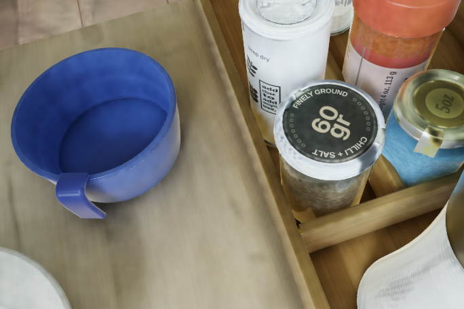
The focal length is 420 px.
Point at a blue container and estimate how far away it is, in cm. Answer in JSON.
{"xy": [128, 118], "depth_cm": 32.5}
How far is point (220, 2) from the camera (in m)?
0.374
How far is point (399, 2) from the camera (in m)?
0.202
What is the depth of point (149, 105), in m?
0.330
